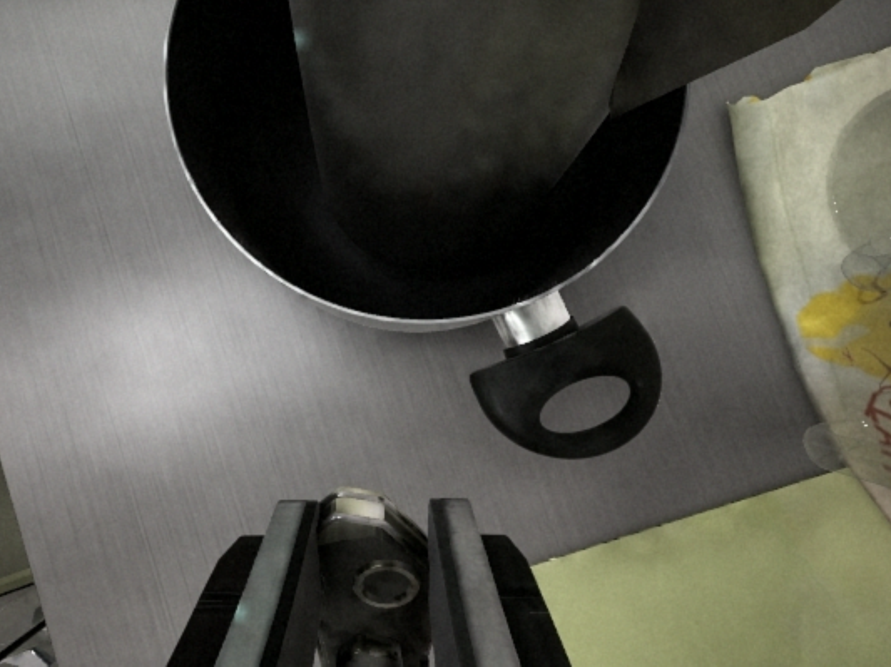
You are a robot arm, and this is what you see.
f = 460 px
- the cream printed sheet seen at x=776, y=203 target offset from fingertips: Right 261 mm, up 64 mm, forward 247 mm.
